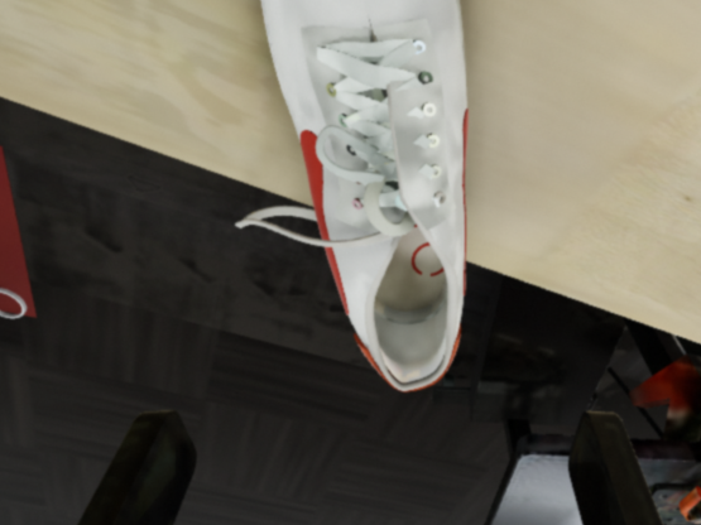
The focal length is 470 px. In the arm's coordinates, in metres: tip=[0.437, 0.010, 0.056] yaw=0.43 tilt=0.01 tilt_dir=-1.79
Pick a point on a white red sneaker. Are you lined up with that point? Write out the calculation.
White red sneaker: at (371, 141)
Spot straight below the gripper: (396, 202)
Gap right in the image ~ -0.010 m
Gap up in the image ~ 0.020 m
Image right, in the arm's axes = (cos(yaw), sin(yaw)) = (cos(0.43), sin(0.43)) = (0.909, 0.417)
Image up, in the arm's axes = (-sin(yaw), cos(yaw)) = (-0.417, 0.909)
Move = gap right * image right + gap up * image up = -0.010 * (0.909, 0.417) + 0.020 * (-0.417, 0.909) = (-0.017, 0.014) m
New position = tip + move = (0.437, 0.010) + (-0.017, 0.014) = (0.420, 0.024) m
Length of the move = sqrt((-0.017)**2 + 0.014**2) = 0.022 m
Lined up (within 0.02 m)? 0.022 >= 0.02, so no
